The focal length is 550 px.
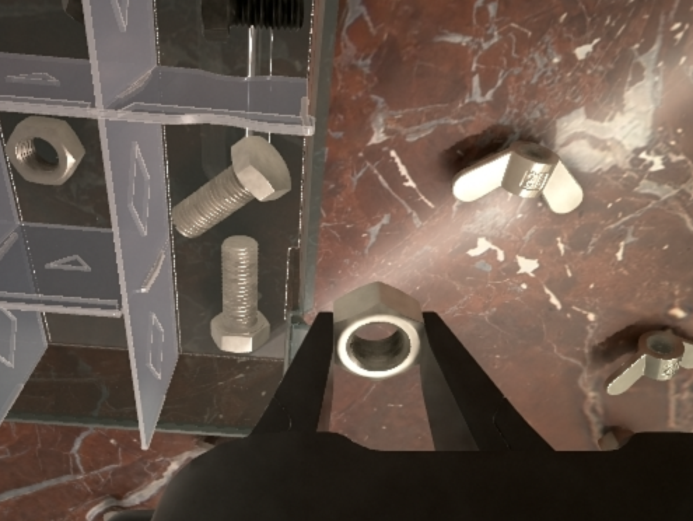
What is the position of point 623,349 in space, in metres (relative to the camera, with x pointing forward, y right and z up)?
(0.281, 0.139, -0.044)

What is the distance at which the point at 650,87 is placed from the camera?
0.691ft

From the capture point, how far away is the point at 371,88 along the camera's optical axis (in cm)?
20.9

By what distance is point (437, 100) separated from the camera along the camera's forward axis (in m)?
0.212

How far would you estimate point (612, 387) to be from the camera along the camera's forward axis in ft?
0.891

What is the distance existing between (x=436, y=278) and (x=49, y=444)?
0.799ft

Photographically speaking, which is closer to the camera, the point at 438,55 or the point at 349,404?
the point at 438,55

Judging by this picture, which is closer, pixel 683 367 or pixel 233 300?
pixel 233 300

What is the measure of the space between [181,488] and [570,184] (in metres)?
0.215

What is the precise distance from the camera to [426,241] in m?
0.245

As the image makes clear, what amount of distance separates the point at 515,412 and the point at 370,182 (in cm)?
13.4

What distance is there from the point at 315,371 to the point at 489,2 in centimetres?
14.7

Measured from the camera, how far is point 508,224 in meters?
0.241

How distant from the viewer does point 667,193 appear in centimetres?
23.5

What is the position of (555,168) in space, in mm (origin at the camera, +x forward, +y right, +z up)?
(216, 81, 36)

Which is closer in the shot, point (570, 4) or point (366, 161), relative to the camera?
point (570, 4)

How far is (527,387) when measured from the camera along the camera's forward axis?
11.58 inches
